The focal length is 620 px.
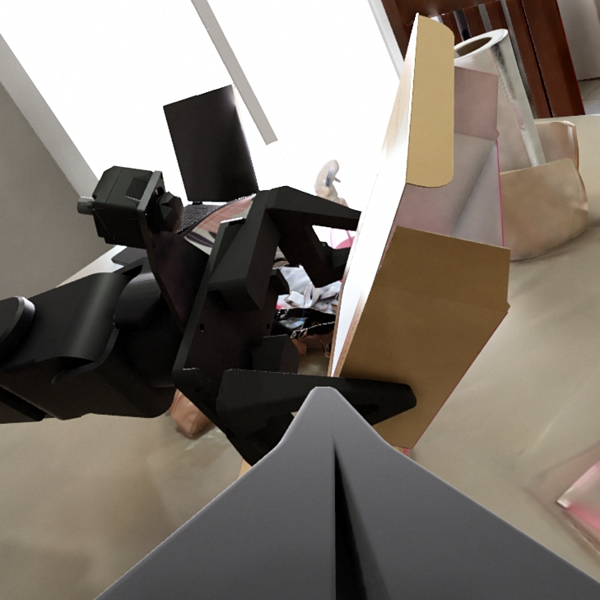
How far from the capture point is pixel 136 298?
313mm

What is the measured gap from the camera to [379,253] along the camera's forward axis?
0.656ft

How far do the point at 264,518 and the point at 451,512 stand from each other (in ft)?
0.061

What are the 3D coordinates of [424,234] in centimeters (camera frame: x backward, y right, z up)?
(-18.3, 3.7, 1.9)

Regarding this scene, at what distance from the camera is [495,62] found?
1.857 ft

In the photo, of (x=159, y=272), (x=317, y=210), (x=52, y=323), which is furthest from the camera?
(x=52, y=323)

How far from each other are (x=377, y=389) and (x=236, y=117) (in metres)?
0.926

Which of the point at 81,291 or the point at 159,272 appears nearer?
the point at 159,272

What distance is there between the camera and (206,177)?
127.4 cm

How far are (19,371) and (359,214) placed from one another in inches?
8.12

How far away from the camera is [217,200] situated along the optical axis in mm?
1270

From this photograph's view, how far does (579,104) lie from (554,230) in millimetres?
567

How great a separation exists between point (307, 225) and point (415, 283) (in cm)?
13.0

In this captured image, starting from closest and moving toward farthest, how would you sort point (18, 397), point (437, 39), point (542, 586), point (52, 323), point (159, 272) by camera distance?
point (542, 586) → point (437, 39) → point (159, 272) → point (52, 323) → point (18, 397)

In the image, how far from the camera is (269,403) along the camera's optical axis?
25.1 centimetres

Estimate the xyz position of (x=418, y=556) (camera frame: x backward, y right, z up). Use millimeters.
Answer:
(-53, 10, -22)

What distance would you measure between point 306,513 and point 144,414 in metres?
0.296

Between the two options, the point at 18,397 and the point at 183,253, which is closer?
the point at 183,253

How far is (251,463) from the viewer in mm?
289

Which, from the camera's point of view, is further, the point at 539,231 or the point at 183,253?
the point at 539,231

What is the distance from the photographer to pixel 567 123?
0.610m

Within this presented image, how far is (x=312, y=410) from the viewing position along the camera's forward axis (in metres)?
0.099

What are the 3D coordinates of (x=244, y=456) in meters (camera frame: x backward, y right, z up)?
(-0.283, -0.026, -0.072)
